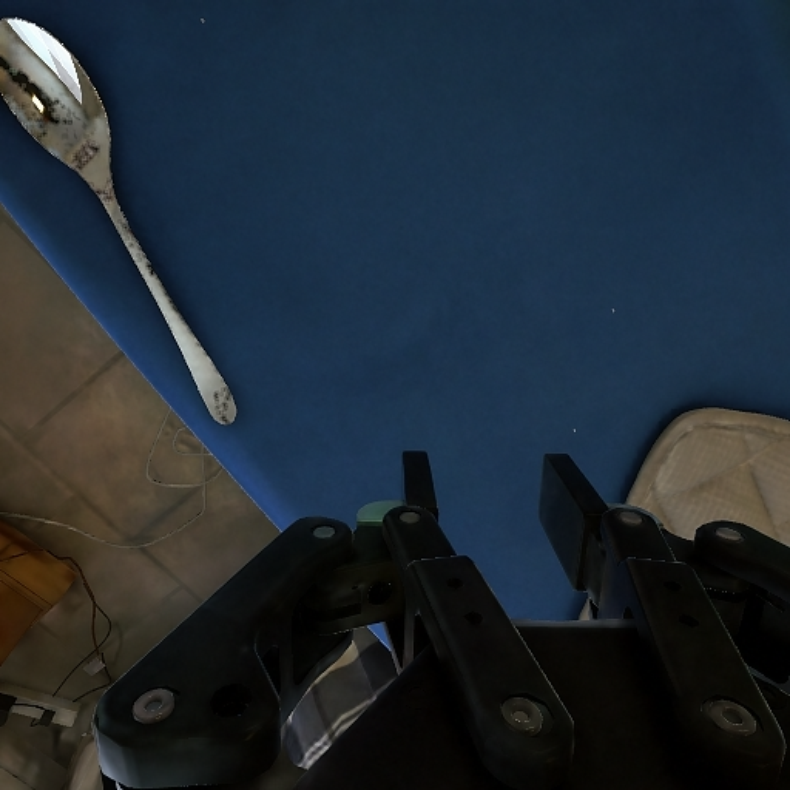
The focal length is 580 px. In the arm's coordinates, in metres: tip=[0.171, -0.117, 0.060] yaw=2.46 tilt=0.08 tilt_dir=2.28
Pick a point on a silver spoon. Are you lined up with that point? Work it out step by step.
Silver spoon: pixel (43, 94)
Spot straight below the gripper: (425, 370)
Error right in the picture ≈ -0.159 m
Error up in the picture ≈ 0.116 m
Picture right, in the arm's axes = (cos(yaw), sin(yaw)) = (cos(2.46), sin(2.46)) = (-0.777, 0.630)
Picture up, in the arm's axes = (-sin(yaw), cos(yaw)) = (-0.630, -0.777)
Move = error right · picture right + error up · picture up = -0.159 · (-0.777, 0.630) + 0.116 · (-0.630, -0.777) = (0.050, -0.190) m
New position = tip + move = (0.171, -0.117) + (0.050, -0.190) = (0.221, -0.307) m
Length of the move = √(0.050² + (-0.190)²) = 0.196 m
Lined up (within 0.02 m)? 0.196 ≥ 0.02, so no
